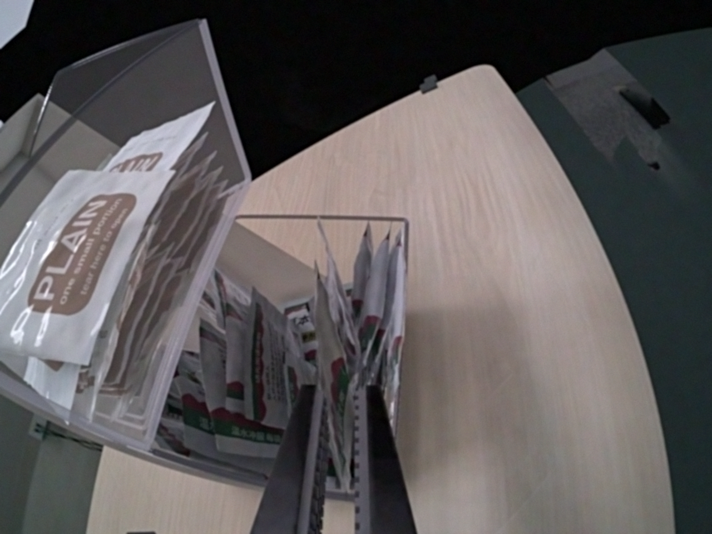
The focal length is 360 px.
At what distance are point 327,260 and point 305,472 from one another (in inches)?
5.37

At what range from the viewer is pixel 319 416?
0.088 m

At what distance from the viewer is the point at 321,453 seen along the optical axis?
3.10 inches

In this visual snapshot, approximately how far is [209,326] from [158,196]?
89 mm

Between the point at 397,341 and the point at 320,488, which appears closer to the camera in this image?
the point at 320,488

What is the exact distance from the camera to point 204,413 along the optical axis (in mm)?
143

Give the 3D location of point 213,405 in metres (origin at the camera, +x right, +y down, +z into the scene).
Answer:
(-0.054, 0.053, 0.121)

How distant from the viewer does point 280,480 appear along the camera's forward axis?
66 millimetres

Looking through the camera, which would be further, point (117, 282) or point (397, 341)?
point (397, 341)

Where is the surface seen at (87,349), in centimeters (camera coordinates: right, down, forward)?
(-6.4, 2.0, 6.7)

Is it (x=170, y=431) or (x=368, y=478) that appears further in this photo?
(x=170, y=431)

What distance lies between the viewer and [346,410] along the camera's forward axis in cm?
11.1

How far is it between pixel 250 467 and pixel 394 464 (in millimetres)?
94

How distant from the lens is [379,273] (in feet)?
0.466

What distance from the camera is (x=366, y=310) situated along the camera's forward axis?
133 millimetres

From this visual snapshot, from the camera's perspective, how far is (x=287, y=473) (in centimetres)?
6.8

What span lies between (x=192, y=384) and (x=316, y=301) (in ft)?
0.259

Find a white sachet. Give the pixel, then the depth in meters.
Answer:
(392, 348), 0.123 meters
